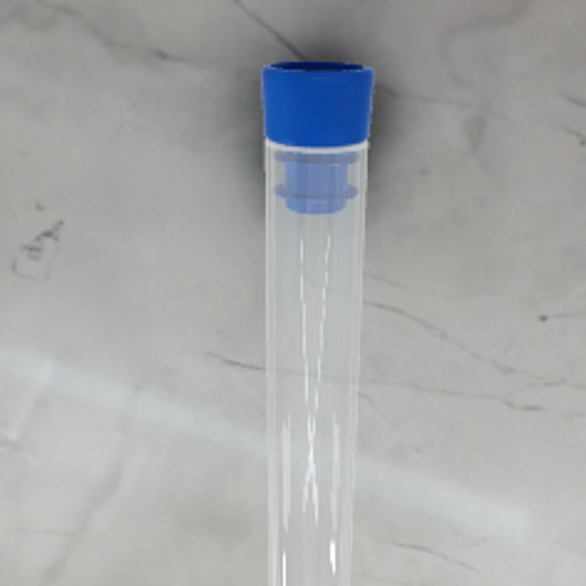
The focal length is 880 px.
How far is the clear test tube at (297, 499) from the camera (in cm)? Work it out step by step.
Actual size ~ 1.4 cm
Opposite edges: (268, 499), (352, 499)
Size in pixels = 352 - 268 = 84 px
Depth = focal length * actual size / size in pixels = 880 * 1.4 / 84 = 14.7 cm
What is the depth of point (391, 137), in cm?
13.7
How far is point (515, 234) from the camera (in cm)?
14.4
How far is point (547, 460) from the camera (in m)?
0.163
